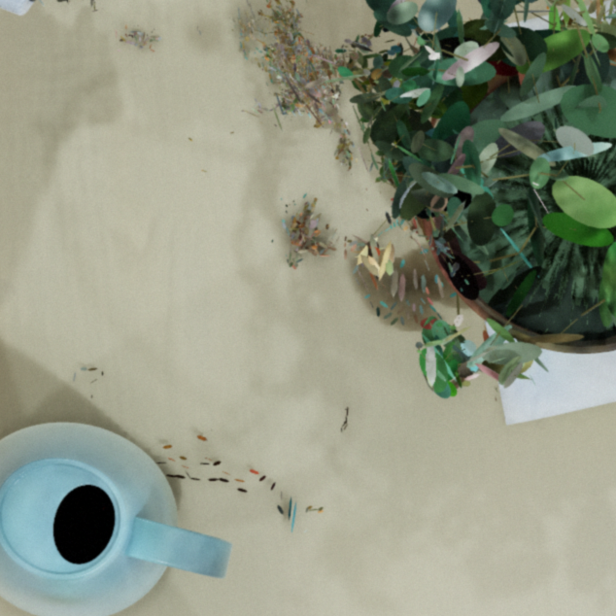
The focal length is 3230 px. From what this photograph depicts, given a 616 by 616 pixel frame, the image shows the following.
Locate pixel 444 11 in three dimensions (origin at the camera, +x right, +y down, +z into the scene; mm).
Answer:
(86, -188, 2050)

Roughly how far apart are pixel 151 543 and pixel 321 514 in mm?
190

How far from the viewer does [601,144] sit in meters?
2.06

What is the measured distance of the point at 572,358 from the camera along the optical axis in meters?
2.28

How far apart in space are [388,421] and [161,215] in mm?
215

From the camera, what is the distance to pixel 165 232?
89.74 inches

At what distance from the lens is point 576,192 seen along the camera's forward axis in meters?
2.05

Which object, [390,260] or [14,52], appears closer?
[390,260]

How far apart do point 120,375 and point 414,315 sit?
210 millimetres

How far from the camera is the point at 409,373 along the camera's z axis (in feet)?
7.47

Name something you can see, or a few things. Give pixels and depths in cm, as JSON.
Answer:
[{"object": "blue watering can", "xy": [79, 473], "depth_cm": 210.0}]

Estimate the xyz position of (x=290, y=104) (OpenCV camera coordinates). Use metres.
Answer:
(-0.012, -0.139, 2.213)

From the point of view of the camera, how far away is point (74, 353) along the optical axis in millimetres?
2272

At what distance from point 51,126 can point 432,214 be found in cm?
31.5

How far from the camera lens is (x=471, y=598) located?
2.27 meters

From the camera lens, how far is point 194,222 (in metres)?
2.28

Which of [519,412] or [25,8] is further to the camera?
[519,412]
